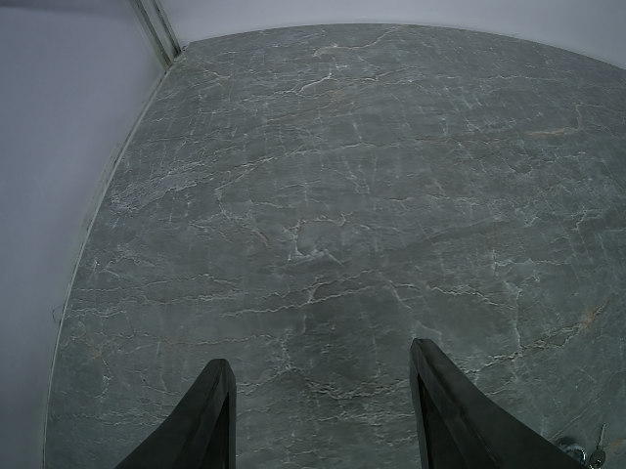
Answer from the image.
1. depth of point (399,413)
(in inches) No need to be exact. Just the number.
6
2. For the log: distance between point (399,413) and the small silver key at pixel (600,446)? (in inches) No need to be exact. Just the number.
6
3. What's the z-distance of the small silver key at pixel (600,446) from the camera? (in inches) No need to be exact. Just the number.
5
4. please estimate depth for point (249,451)
(in inches) No need to be exact. Just the number.
6
5. What's the camera's distance to point (514,245)? (in inches) No need to be exact. Just the number.
8
